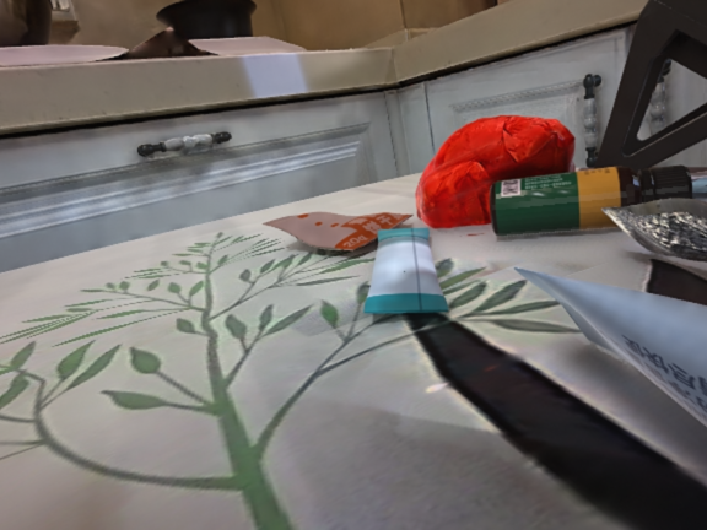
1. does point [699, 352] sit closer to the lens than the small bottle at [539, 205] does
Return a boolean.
true
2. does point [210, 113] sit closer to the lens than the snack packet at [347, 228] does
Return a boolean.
false
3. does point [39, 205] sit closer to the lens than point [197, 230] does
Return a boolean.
false
